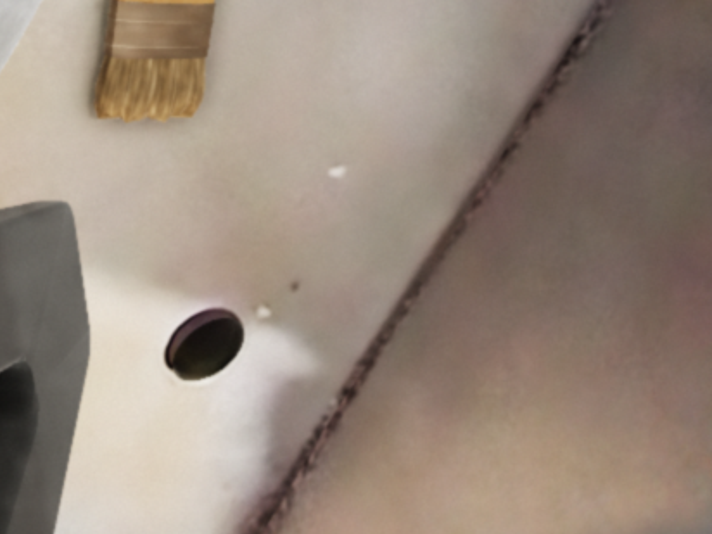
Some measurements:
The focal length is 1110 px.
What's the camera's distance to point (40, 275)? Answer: 8.1 centimeters
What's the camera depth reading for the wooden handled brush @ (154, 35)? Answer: 50.5 centimeters
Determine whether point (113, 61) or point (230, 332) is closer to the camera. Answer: Point (113, 61)
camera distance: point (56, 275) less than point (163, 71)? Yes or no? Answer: Yes
